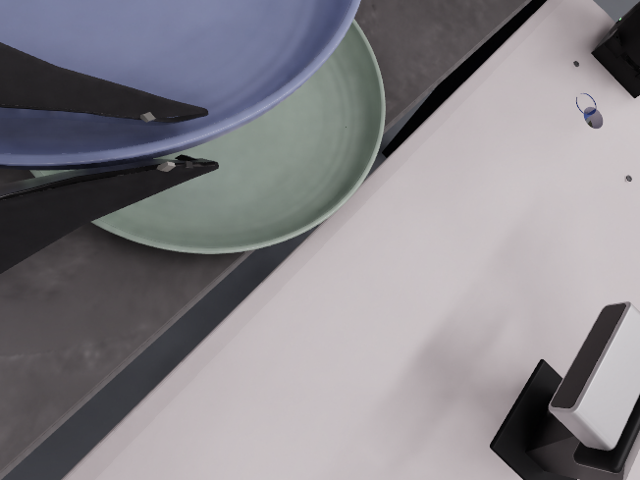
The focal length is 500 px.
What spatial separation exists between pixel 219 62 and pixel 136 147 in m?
0.06

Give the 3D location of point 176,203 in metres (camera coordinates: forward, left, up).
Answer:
(0.278, 0.075, 0.020)

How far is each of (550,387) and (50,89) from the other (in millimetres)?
303

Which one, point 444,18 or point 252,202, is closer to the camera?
point 252,202

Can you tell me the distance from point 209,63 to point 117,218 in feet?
0.38

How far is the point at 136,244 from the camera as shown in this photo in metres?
0.27

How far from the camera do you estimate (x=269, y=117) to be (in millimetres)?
302

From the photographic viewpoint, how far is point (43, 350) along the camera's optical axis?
25.3 centimetres

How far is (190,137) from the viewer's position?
13.9 cm

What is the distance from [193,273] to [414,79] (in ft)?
0.64

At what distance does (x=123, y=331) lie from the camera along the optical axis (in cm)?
26.1

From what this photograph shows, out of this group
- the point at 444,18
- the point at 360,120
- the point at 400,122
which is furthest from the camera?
the point at 400,122

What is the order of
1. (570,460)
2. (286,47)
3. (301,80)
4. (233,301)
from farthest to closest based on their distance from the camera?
(233,301) > (570,460) > (286,47) > (301,80)

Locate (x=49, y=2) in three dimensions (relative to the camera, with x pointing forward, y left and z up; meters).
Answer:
(0.173, 0.087, 0.078)

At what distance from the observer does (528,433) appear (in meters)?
0.29

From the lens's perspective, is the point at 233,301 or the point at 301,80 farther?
the point at 233,301

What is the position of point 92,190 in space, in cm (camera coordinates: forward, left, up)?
(12.7, 5.3, 1.2)

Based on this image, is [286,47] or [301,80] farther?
[286,47]

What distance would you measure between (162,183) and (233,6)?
85 millimetres

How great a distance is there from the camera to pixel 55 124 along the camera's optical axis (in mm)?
160

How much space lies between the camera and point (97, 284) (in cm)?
26.4

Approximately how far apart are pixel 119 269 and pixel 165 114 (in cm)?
15.1

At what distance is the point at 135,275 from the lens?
0.881ft
